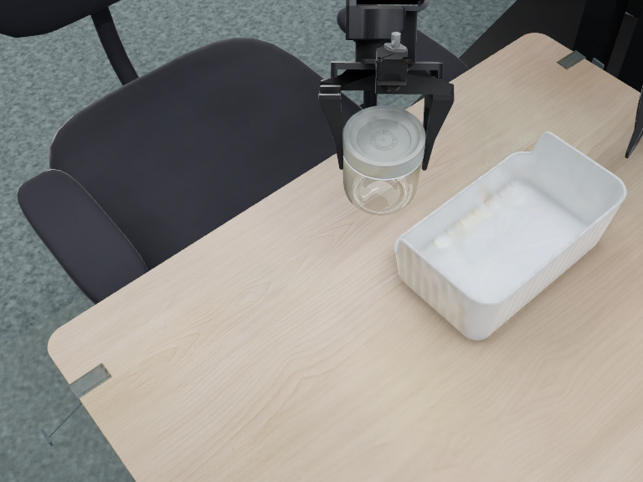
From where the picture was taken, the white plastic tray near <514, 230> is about 91 centimetres away.
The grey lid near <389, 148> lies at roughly 73 centimetres from the camera.
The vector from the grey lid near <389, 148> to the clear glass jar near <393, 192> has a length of 4 centimetres.
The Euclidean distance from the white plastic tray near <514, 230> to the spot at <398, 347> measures 21 centimetres.
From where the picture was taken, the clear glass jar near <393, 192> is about 74 centimetres away.
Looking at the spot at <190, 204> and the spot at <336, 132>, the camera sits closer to the spot at <336, 132>.
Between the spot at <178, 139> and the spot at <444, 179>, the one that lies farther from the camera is the spot at <178, 139>.
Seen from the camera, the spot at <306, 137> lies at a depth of 123 centimetres.
